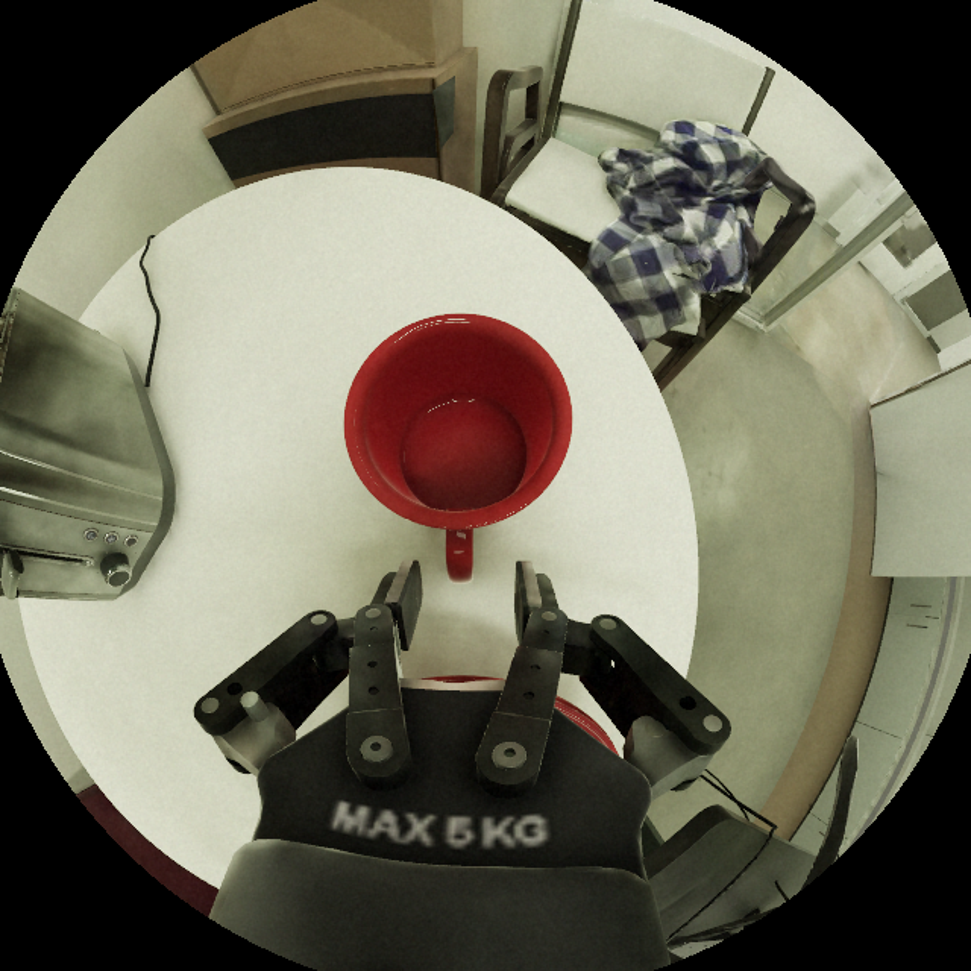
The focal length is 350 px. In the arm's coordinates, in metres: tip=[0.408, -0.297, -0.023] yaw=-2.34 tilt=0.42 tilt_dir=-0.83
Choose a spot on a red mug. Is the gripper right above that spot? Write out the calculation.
Red mug: pixel (484, 389)
Where the gripper would land: (468, 569)
Gap right in the image ≈ 0.009 m
Gap up in the image ≈ 0.102 m
Image right, in the arm's axes = (cos(yaw), sin(yaw)) = (cos(-2.34), sin(-2.34)) = (-0.696, -0.718)
Image up, in the arm's axes = (-sin(yaw), cos(yaw)) = (0.718, -0.696)
Move = gap right × image right + gap up × image up = 0.009 × (-0.696, -0.718) + 0.102 × (0.718, -0.696) = (0.067, -0.077) m
Goal = tip + move = (0.408, -0.297) + (0.067, -0.077) = (0.475, -0.374) m
Distance to move = √(0.067² + (-0.077)²) = 0.102 m
Lined up (within 0.02 m)? 0.102 ≥ 0.02, so no
